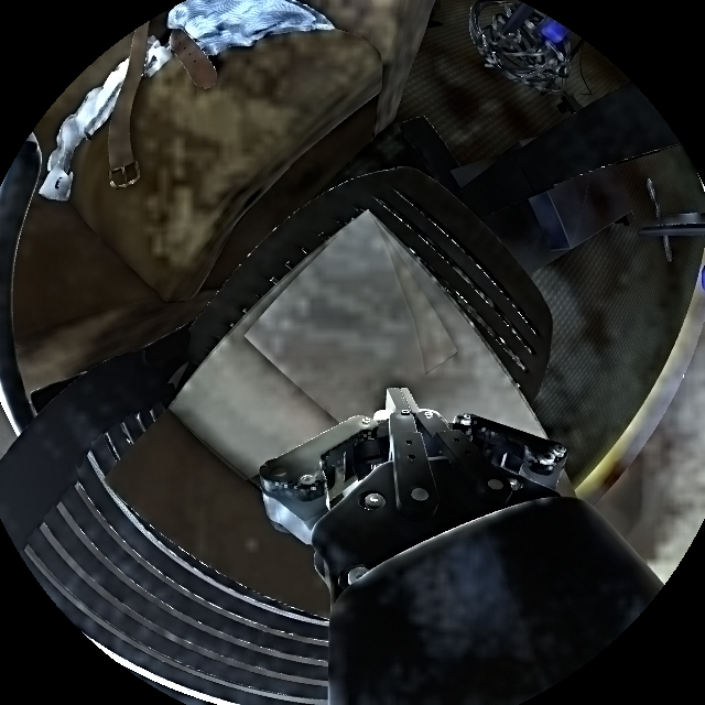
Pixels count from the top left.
Between point (629, 289) and the brown strap seen at (123, 153), the one that lies farther from the camera is point (629, 289).
The straight-line distance between point (629, 289) and the brown strap seen at (123, 153) is 1735 millimetres.
Comparing point (221, 163) with point (489, 469), the nearer to the camera is point (489, 469).
The distance between the camera and point (589, 184) comes out to 473 millimetres.
The distance from the camera to point (90, 285) is 218 millimetres.
Along the camera's viewing axis, point (529, 159) is 291 millimetres out.
Going straight from point (221, 163) to point (589, 184) covers 965 millimetres.
The distance between the lens and point (518, 349) is 323 millimetres.
